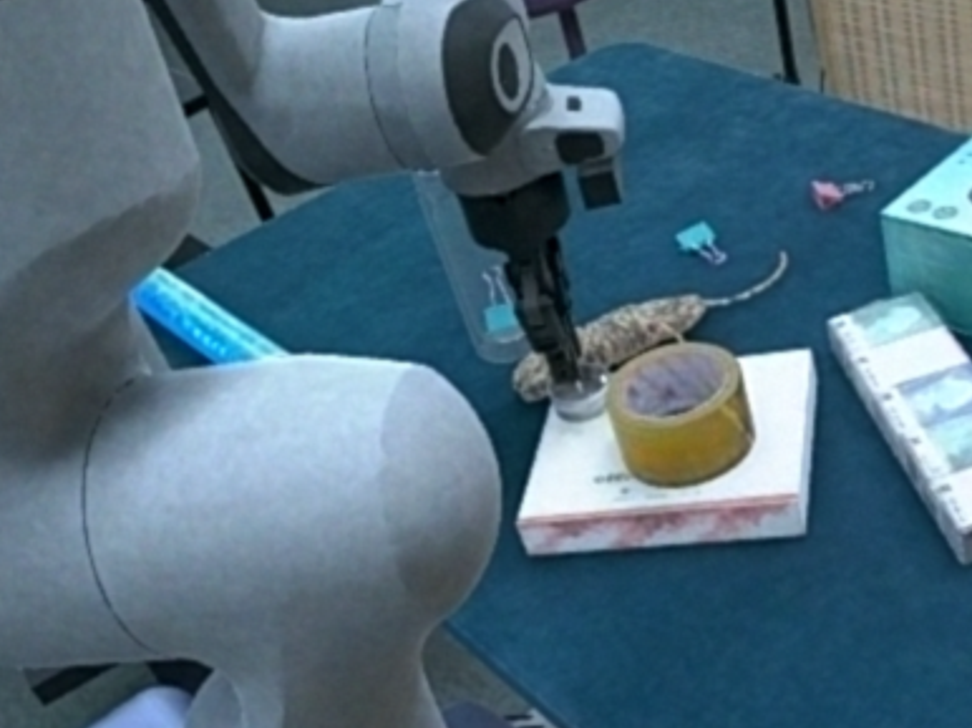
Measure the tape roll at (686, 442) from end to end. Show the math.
Physical size: about 9.7 cm
Edges: (614, 432), (747, 399)
Size in pixels = sqrt((747 - 614)^2 + (432 - 399)^2) = 137 px
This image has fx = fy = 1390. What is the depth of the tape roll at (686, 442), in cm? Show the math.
Depth = focal length * physical size / size in pixels = 1390 * 9.7 / 137 = 98.4 cm
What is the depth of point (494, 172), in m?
0.914
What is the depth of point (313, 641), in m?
0.498
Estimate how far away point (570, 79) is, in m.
1.658
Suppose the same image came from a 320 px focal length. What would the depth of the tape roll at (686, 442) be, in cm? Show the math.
Depth = focal length * physical size / size in pixels = 320 * 9.7 / 137 = 22.7 cm
